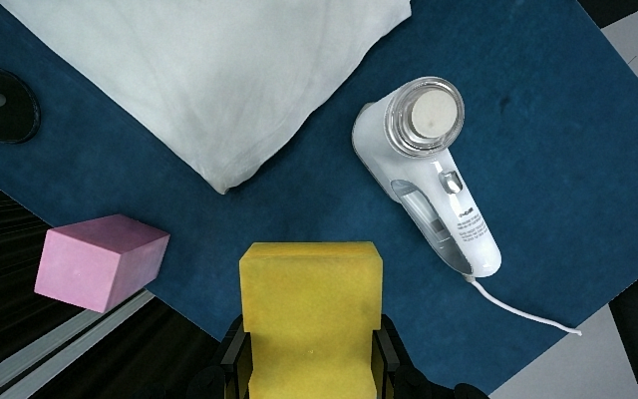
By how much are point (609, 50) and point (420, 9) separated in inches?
8.65

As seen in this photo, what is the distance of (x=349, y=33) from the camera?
7.86 inches

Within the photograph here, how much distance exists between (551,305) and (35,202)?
27.91 inches

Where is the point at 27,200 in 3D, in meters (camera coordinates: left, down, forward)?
(0.370, 0.002, 0.242)

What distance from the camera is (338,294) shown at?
3.56 inches

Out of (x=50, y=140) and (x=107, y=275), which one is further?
(x=50, y=140)

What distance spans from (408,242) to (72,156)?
0.443 m

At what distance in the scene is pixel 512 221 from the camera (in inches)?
9.87

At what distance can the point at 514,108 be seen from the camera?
22.6 centimetres

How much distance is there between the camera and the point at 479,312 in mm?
275

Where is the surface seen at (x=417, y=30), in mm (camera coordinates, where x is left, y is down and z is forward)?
(-109, -188, 212)

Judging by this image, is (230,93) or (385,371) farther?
(230,93)

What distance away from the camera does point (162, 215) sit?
0.826 feet

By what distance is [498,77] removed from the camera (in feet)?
0.722

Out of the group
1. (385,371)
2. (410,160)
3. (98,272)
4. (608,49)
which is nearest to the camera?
(385,371)

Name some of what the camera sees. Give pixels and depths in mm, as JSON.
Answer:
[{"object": "pink cube", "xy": [71, 275], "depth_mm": 190}, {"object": "white handheld steamer", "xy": [428, 187], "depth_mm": 161}]

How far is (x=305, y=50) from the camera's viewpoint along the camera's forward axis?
8.12 inches

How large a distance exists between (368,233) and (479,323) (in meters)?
0.218
